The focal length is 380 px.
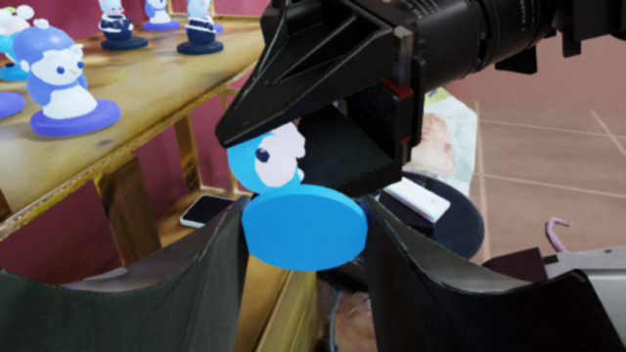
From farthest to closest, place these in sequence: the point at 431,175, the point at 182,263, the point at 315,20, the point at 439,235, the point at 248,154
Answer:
the point at 431,175
the point at 439,235
the point at 315,20
the point at 248,154
the point at 182,263

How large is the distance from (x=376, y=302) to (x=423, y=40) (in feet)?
0.384

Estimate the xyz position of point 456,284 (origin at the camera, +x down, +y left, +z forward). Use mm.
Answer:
(18, -24, 63)

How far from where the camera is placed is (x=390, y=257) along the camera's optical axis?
98 mm

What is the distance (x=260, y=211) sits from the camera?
0.124 meters

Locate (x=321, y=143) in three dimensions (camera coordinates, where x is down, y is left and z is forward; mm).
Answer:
(-19, -5, 217)

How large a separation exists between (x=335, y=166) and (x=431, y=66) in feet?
0.241

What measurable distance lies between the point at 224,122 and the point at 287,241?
0.055 meters

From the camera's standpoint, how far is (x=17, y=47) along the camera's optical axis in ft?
0.610

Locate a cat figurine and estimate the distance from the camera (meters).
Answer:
[203, 31], 0.356 meters

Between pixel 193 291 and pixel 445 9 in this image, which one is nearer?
pixel 193 291

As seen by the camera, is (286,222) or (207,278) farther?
(286,222)

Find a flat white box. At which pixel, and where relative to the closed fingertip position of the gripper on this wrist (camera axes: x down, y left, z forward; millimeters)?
[410,189], offset (24, -220, 701)

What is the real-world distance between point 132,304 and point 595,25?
234 mm

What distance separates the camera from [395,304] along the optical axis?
95mm

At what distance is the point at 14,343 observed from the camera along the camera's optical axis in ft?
0.117

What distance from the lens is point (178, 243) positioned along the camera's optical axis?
9.4 cm

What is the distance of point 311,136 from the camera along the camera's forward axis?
22.2cm

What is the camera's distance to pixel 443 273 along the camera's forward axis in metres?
0.073
